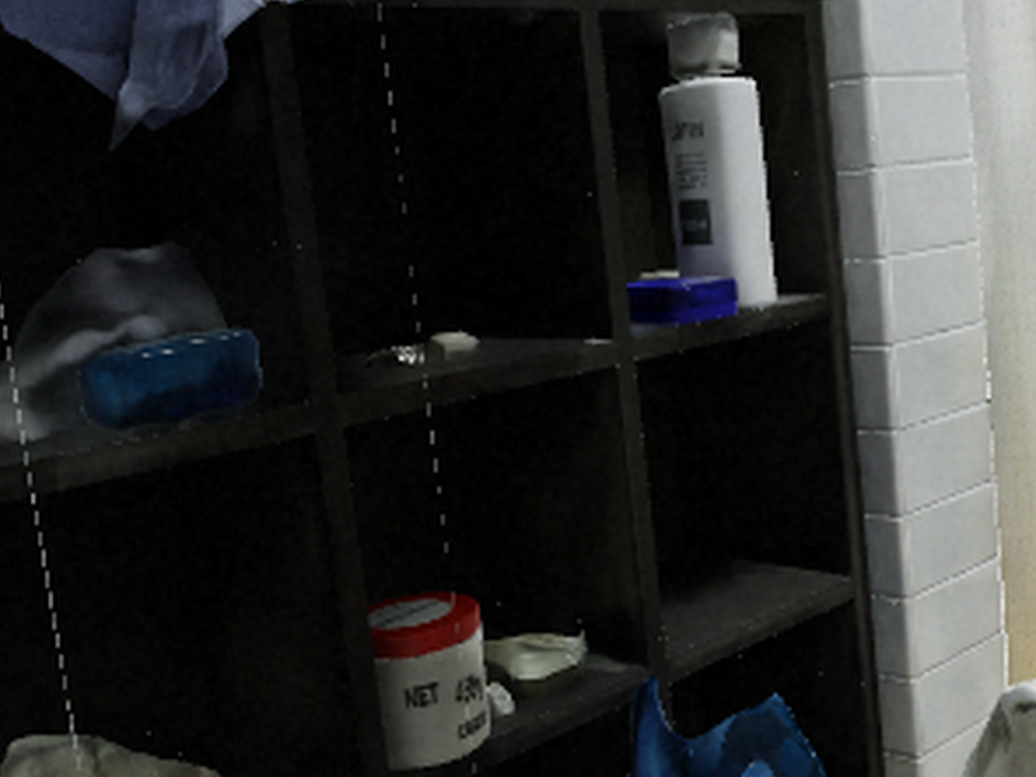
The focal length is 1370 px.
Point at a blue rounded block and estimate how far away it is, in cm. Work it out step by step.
Pixel: (225, 358)
Edges: (81, 398), (258, 362)
Span in pixels = √((258 − 81)² + (398 − 362)²) = 181 px
Real span ≈ 9.9 cm
Depth = focal length × real span ÷ span in pixels = 1370 × 9.9 ÷ 181 = 74.9 cm
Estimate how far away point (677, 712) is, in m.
1.34
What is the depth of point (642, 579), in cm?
102.0
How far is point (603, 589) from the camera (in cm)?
105.0
